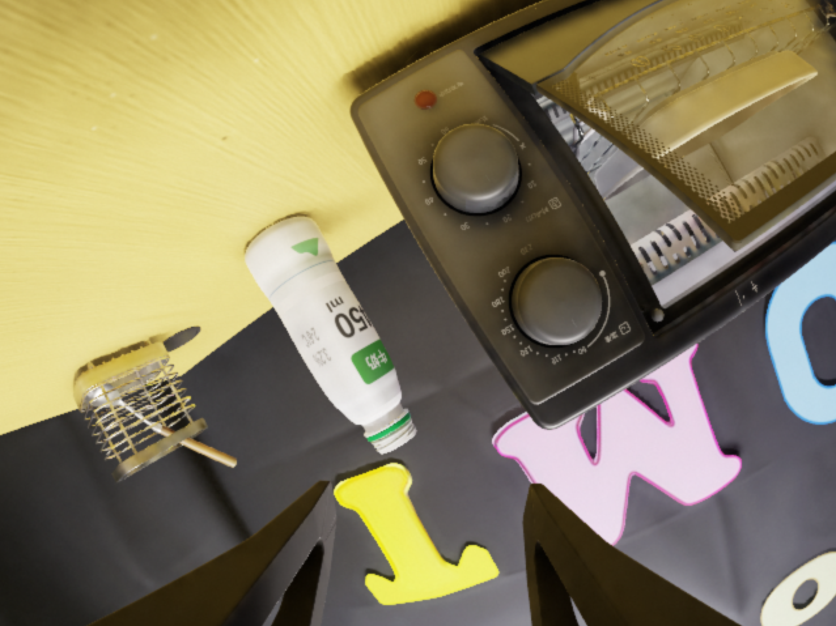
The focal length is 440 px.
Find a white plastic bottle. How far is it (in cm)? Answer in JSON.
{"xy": [339, 360], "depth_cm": 31.2}
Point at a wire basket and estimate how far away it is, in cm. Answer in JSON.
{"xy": [134, 361], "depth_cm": 35.0}
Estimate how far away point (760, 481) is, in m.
0.549
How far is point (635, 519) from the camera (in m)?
0.621
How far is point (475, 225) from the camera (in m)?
0.175
